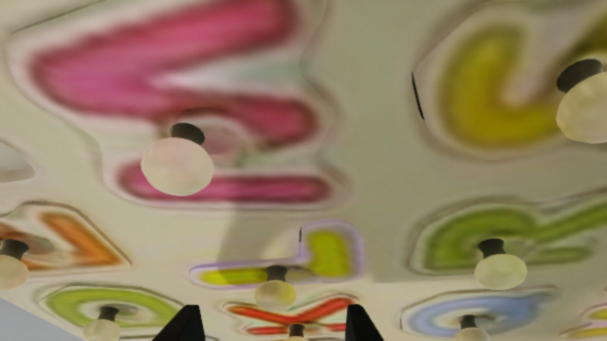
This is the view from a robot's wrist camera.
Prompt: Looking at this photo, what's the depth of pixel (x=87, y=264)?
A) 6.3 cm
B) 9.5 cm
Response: B)

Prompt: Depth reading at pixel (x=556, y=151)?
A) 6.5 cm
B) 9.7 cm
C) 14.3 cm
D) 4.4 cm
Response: A)

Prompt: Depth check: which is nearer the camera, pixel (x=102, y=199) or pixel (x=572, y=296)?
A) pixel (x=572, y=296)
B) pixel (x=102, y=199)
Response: B)

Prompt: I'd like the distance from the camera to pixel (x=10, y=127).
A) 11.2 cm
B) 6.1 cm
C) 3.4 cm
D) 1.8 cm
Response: B)

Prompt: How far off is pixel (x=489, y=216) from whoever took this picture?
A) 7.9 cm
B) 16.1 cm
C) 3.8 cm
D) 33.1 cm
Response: A)

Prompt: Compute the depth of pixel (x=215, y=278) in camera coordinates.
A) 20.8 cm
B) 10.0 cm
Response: B)

